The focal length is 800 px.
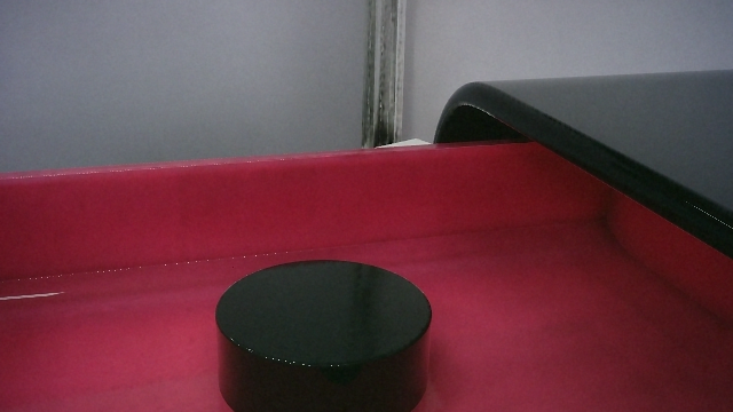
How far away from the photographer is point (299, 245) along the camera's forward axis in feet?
0.715

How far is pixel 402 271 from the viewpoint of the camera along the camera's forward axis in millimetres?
219

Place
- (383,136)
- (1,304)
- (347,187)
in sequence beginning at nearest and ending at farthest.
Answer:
(1,304)
(347,187)
(383,136)

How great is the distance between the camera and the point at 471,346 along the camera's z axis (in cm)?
18.6

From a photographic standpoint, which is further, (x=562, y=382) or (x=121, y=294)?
(x=121, y=294)

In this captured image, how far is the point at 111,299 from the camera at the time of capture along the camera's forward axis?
0.653 feet

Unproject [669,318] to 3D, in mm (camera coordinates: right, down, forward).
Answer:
(76, 28, 200)

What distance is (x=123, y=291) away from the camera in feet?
0.661

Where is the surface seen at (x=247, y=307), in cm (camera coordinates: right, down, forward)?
(-2.5, 2.1, 16.5)

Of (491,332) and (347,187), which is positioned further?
(347,187)

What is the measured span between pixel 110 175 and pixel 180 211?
20mm

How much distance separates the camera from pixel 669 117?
0.582 feet

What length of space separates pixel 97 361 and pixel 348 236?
0.249 feet

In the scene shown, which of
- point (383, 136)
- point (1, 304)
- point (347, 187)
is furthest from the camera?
point (383, 136)

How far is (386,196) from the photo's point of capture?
221mm

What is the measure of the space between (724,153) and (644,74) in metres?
0.073

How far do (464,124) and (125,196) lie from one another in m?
0.096

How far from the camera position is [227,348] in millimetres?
156

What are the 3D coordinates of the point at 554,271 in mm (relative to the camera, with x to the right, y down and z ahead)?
(53, 19, 223)

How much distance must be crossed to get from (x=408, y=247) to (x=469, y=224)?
20mm

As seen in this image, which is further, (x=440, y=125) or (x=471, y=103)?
(x=440, y=125)

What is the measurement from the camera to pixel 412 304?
16.8 cm

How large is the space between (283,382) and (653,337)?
0.312 ft
